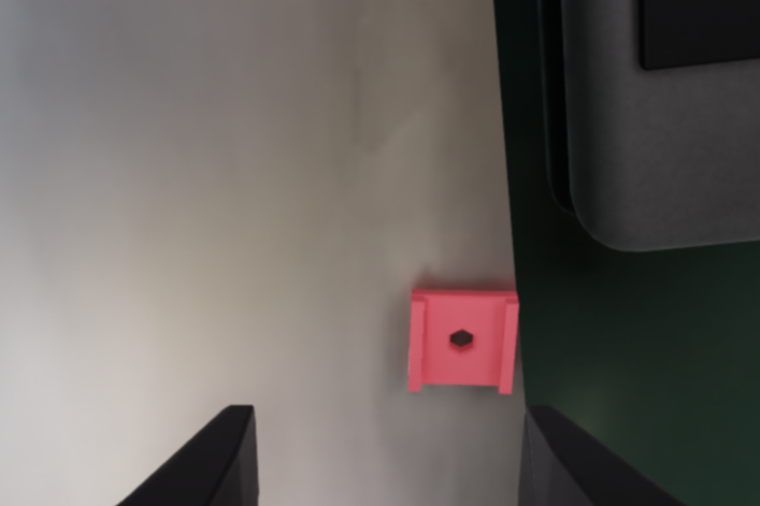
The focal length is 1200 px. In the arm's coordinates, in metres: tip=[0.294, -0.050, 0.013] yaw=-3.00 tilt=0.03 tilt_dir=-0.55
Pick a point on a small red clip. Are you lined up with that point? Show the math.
Small red clip: at (430, 317)
Going straight down, the gripper lands at: (389, 310)
Offset right in the image ≈ 0.006 m
Offset up in the image ≈ 0.000 m
Image right, in the arm's axes = (cos(yaw), sin(yaw)) = (cos(-3.00), sin(-3.00)) = (-0.990, -0.141)
Image up, in the arm's axes = (-sin(yaw), cos(yaw)) = (0.141, -0.990)
Move = offset right × image right + offset up × image up = 0.006 × (-0.990, -0.141) + 0.000 × (0.141, -0.990) = (-0.006, -0.001) m
Goal = tip + move = (0.294, -0.050) + (-0.006, -0.001) = (0.288, -0.051) m
Length of the move = √((-0.006)² + (-0.001)²) = 0.006 m
Lined up (within 0.02 m)? 0.006 < 0.02, so yes
